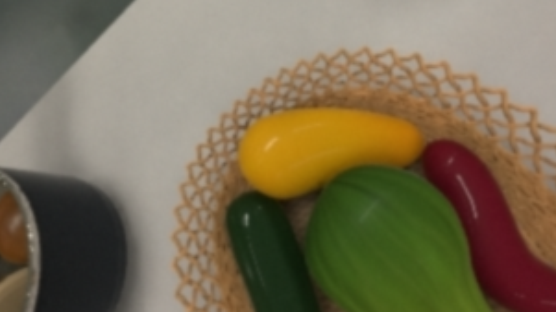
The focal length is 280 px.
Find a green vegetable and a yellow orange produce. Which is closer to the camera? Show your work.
Green vegetable: pixel (435, 296), depth ≈ 14.4 cm
Yellow orange produce: pixel (287, 167), depth ≈ 17.2 cm
Compare the depths: 14.4 < 17.2
Closer to the camera: green vegetable
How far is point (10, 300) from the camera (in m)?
0.19
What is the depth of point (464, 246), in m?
0.15
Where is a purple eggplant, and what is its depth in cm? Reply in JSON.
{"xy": [457, 176], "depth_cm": 17.0}
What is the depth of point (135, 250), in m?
0.24
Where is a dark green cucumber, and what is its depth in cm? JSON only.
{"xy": [268, 252], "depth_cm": 17.5}
